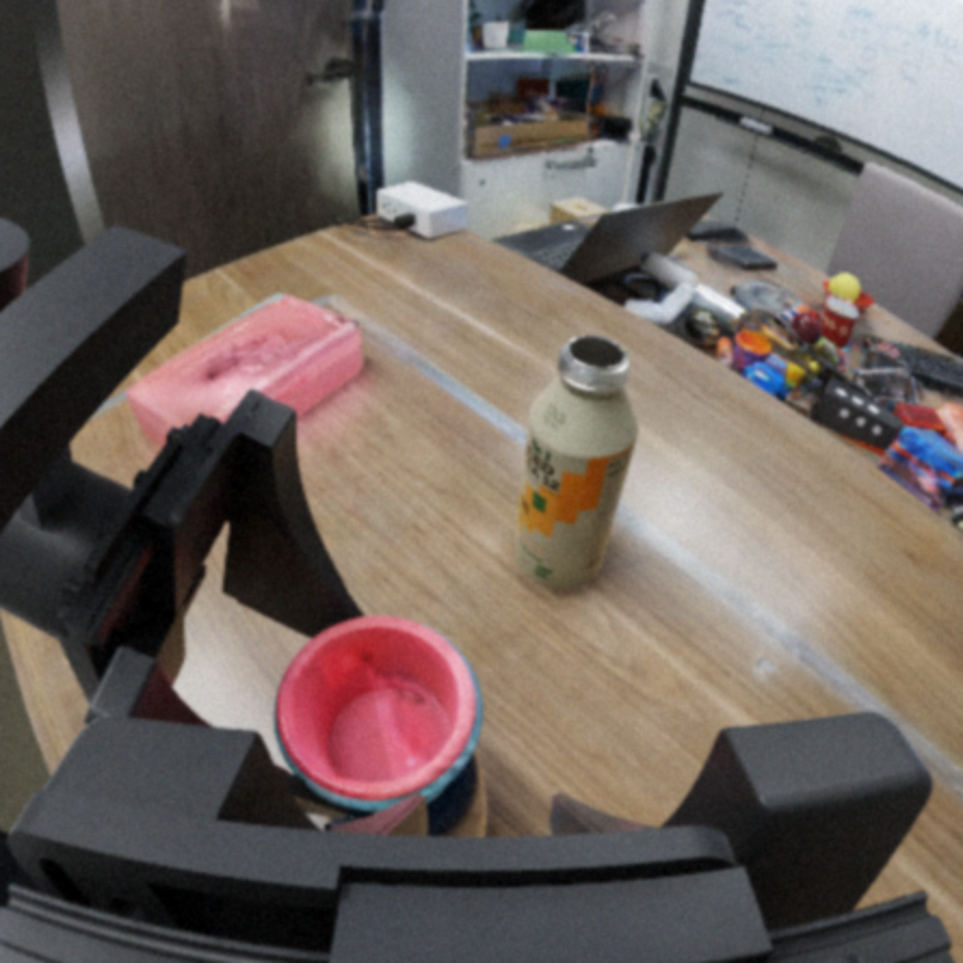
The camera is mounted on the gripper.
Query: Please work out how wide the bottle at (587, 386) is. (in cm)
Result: About 6.2 cm.
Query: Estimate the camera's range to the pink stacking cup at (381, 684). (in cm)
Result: About 25.3 cm.
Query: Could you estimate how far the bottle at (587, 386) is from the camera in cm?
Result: About 31.8 cm.
